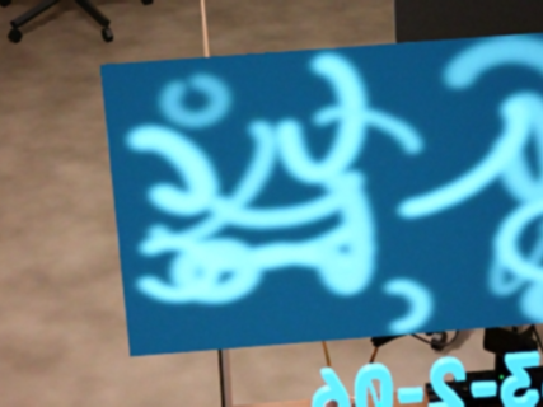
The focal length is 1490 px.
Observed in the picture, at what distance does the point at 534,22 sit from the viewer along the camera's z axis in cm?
409.1

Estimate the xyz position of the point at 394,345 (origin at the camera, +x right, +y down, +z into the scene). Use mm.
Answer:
(337, 387, 4066)

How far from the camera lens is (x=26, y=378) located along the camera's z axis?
3.992 metres

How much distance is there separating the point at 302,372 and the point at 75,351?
0.632m

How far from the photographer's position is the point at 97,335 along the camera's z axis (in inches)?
163.34

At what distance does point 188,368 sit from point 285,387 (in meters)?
0.276

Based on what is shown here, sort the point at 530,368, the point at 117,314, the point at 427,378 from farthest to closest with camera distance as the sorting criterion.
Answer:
the point at 117,314 → the point at 427,378 → the point at 530,368

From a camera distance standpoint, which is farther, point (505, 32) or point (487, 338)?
point (505, 32)

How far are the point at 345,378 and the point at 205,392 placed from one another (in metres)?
0.373

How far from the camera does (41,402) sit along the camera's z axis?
3.903 meters

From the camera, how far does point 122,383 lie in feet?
12.994

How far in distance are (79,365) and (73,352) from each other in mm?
63

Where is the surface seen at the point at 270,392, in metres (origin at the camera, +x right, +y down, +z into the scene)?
(-0.003, 0.497, 3.909)

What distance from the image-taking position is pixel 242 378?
3963 millimetres

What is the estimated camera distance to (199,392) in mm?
3918

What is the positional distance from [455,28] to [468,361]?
0.907 metres

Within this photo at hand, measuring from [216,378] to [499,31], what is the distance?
1.222 meters

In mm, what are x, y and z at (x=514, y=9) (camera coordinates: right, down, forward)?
(664, -530, 4072)

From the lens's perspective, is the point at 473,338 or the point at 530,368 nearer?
the point at 530,368

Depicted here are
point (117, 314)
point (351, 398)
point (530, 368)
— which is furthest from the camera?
point (117, 314)

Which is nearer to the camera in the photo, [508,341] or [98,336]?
[508,341]

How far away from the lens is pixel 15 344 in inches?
162.41

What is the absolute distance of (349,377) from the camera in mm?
3954
